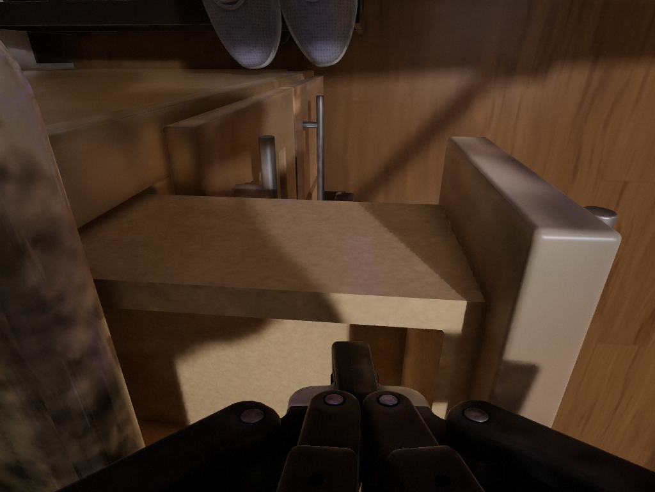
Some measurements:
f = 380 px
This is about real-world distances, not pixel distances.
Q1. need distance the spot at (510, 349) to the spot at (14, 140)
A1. A straight line from the spot at (510, 349) to the spot at (14, 140) would be 11.7 centimeters long.

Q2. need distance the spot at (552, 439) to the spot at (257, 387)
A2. A straight line from the spot at (552, 439) to the spot at (257, 387) would be 19.9 centimeters long.

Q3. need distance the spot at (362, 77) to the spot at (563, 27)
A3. A straight line from the spot at (362, 77) to the spot at (563, 27) would be 40.3 centimeters long.

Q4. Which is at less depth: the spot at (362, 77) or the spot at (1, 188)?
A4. Between the spot at (362, 77) and the spot at (1, 188), the one closer to the camera is the spot at (1, 188).

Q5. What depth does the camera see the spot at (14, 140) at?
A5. The spot at (14, 140) has a depth from the camera of 7.0 centimeters.

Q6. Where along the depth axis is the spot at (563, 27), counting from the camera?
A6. The z-distance from the camera to the spot at (563, 27) is 76.0 centimeters.

